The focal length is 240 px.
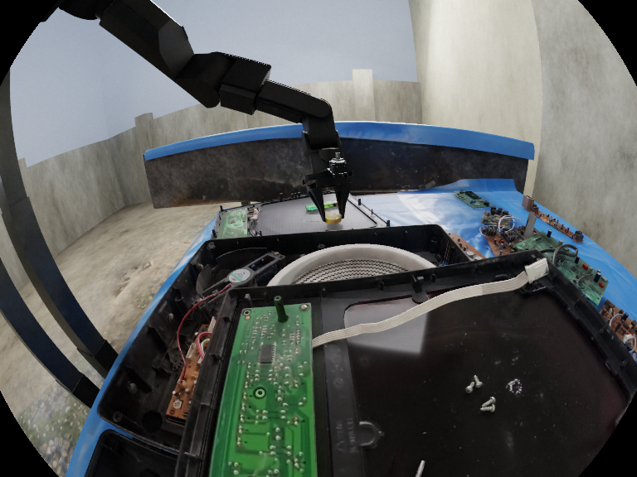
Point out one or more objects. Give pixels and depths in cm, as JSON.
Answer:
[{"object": "green circuit board", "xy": [288, 416], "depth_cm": 11.9}, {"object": "small green board", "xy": [473, 199], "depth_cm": 62.4}]

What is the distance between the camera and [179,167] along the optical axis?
84.5 cm

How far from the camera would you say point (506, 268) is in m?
0.225

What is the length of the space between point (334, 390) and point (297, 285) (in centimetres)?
10.6

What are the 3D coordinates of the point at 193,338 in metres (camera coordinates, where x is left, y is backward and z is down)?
(0.160, -0.265, 0.128)

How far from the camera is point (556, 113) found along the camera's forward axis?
1.757 feet

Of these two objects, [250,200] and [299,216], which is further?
[250,200]

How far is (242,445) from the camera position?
10.1 cm

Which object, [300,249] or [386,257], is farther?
[300,249]

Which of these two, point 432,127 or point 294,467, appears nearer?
point 294,467

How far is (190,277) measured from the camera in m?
0.325

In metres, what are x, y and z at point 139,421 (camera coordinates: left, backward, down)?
(0.184, -0.151, 0.189)

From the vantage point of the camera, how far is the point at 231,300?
8.81 inches

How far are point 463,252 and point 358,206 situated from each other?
34.9cm

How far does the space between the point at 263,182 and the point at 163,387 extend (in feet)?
2.540

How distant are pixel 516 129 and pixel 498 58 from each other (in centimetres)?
60.1

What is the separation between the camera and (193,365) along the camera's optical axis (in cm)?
21.8

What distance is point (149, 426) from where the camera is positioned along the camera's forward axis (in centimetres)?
15.2
